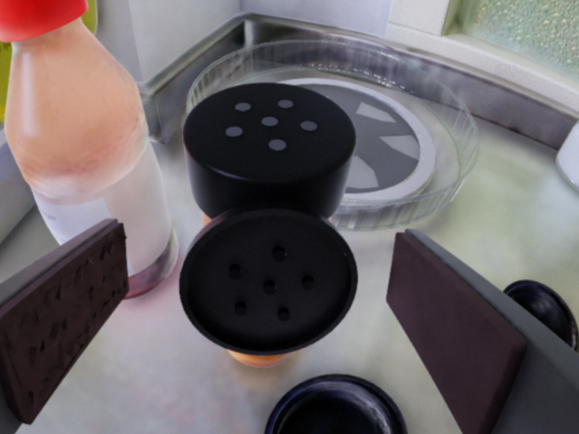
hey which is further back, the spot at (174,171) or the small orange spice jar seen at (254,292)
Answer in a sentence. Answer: Between the spot at (174,171) and the small orange spice jar seen at (254,292), the greater distance from the camera belongs to the spot at (174,171).
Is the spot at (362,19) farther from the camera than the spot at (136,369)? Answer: yep
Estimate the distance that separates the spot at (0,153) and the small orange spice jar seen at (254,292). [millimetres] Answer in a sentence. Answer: The segment joining the spot at (0,153) and the small orange spice jar seen at (254,292) has a length of 183 millimetres.
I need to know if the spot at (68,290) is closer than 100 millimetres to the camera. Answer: yep
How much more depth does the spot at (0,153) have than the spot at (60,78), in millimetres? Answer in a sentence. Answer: The spot at (0,153) sits deeper in the scene than the spot at (60,78), by 72 millimetres.
